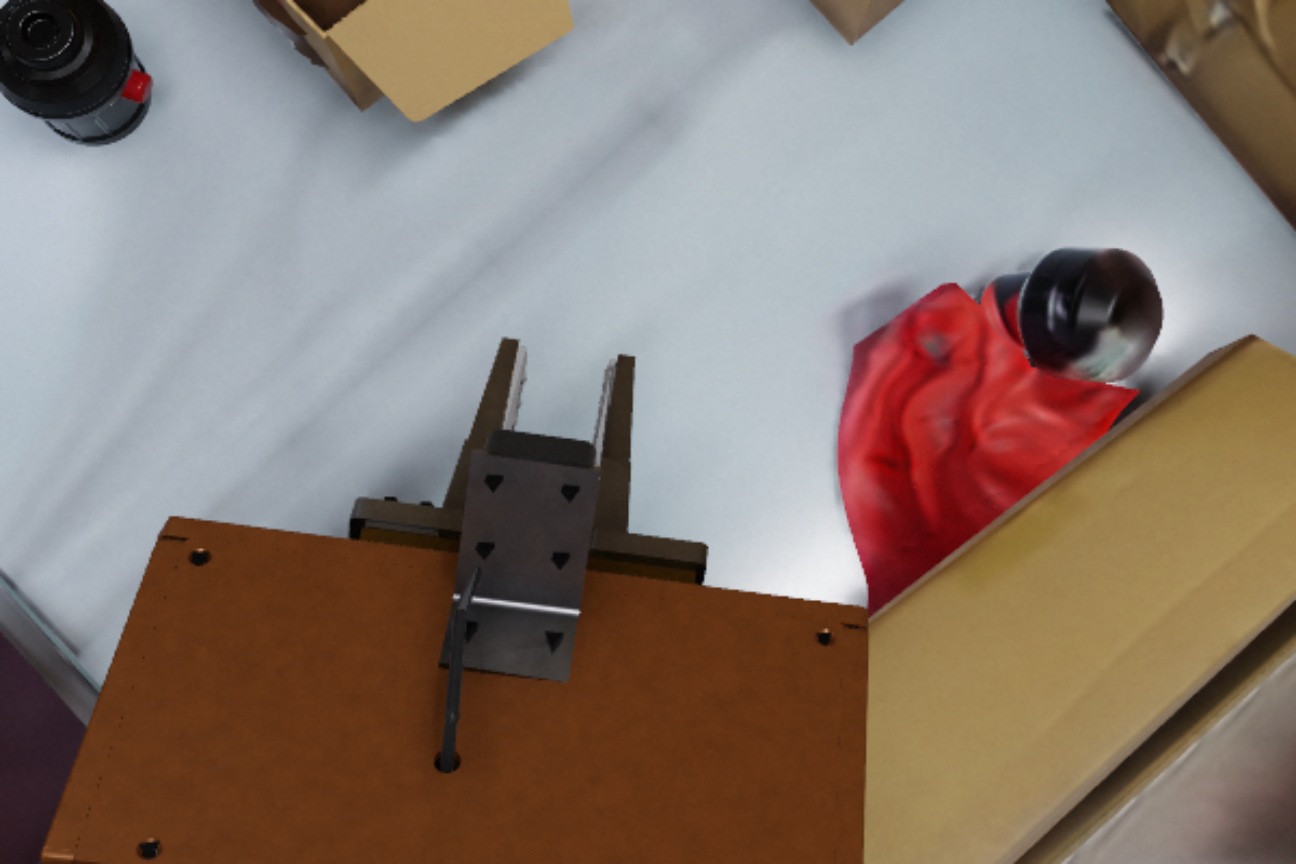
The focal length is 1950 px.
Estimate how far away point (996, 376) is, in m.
0.621
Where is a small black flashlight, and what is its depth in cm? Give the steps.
Position in the image: (63, 72)
Endpoints: (25, 112), (119, 17)
Size in pixels = √((119 - 25)² + (112 - 17)²) = 134 px
Real size ≈ 3.8 cm
Distance = focal length · real size / size in pixels = 1950 · 3.8 / 134 = 55.3 cm
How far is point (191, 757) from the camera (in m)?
0.383
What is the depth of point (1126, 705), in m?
0.484
